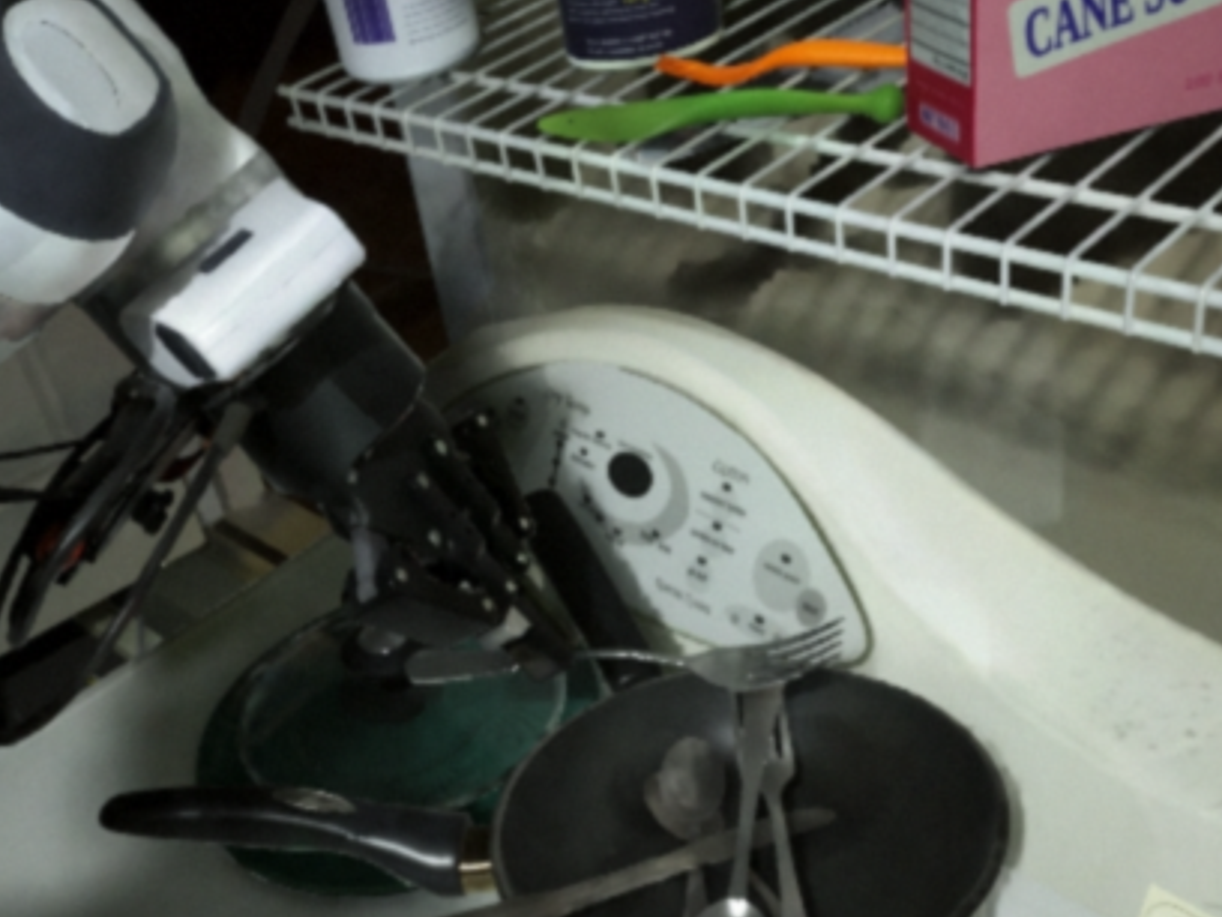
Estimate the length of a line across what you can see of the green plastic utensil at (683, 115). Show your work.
True span ≈ 17.2 cm
Opposite edges: (539, 127), (904, 99)
Span in the image = √((904 − 539)² + (127 − 99)²) = 366 px
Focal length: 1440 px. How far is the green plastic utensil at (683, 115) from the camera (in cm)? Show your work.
Depth = focal length × true span / span in the image = 1440 × 17.2 / 366 = 67.7 cm
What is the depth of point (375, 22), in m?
0.768
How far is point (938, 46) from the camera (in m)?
0.583
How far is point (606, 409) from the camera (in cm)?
84.1
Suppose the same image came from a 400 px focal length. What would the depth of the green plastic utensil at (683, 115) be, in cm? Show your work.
Depth = focal length × true span / span in the image = 400 × 17.2 / 366 = 18.8 cm
